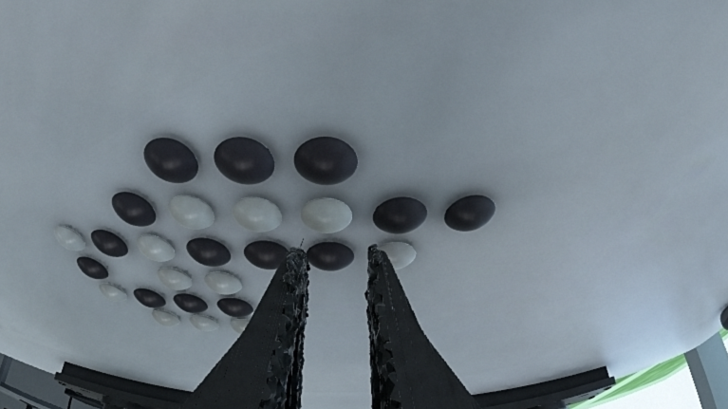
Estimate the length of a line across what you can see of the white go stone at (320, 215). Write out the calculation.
True size ≈ 1.7 cm
Edge pixels: (300, 215), (351, 215)
Size in pixels = 351 − 300 = 51 px
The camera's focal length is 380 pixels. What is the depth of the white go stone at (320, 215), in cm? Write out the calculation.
Distance = focal length × true size / size in pixels = 380 × 1.7 / 51 = 12.7 cm
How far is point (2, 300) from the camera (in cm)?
21.6
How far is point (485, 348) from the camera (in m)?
0.224
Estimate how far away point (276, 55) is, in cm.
8.9
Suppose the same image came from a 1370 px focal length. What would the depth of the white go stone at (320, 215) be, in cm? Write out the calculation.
Distance = focal length × true size / size in pixels = 1370 × 1.7 / 51 = 45.7 cm
